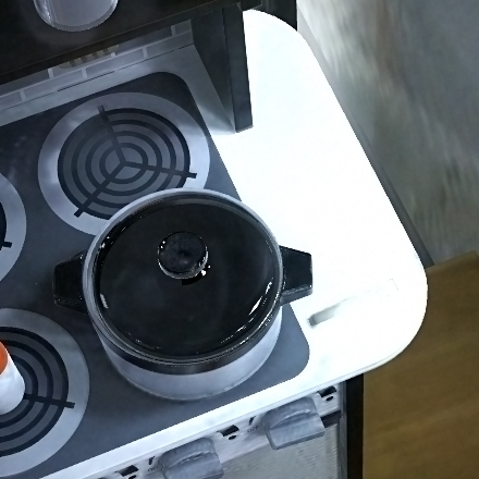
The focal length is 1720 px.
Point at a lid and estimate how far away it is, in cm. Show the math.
Location: (174, 259)
Edge pixels: (91, 280), (284, 280)
Size in the image = 284 - 91 = 193 px
True size: about 11.8 cm
Depth = focal length * true size / size in the image = 1720 * 11.8 / 193 = 105.2 cm
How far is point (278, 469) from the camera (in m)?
1.234
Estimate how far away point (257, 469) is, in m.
1.219
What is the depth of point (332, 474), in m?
1.284
